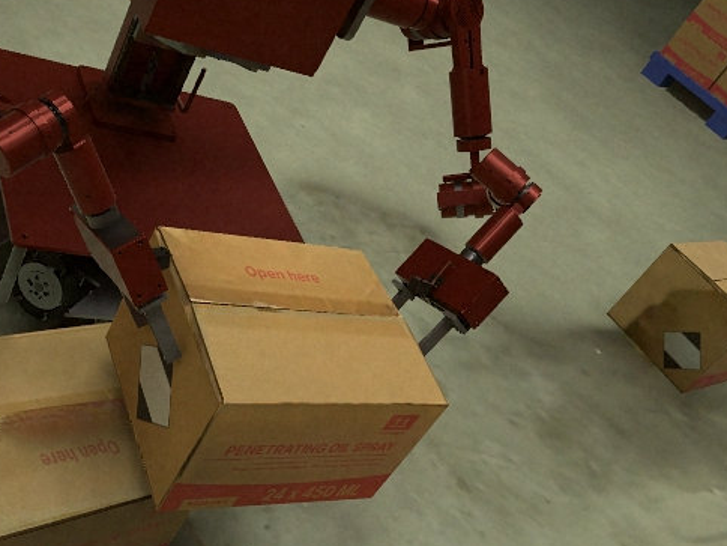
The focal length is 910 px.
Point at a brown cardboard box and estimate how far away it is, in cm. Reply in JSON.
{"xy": [236, 414], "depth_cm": 104.0}
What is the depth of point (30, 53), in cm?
229.7
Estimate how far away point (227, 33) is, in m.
1.392
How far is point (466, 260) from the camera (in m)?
1.319
